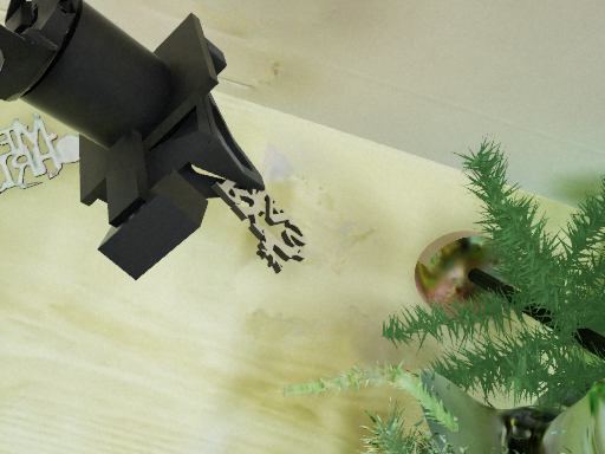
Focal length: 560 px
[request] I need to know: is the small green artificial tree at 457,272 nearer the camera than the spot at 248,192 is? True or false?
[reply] false
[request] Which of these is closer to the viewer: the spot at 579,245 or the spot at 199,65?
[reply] spot at 199,65
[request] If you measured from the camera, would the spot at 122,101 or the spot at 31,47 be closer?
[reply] spot at 31,47
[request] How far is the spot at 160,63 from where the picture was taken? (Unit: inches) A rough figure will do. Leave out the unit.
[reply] 12
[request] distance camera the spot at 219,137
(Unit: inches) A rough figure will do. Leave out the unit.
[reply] 12
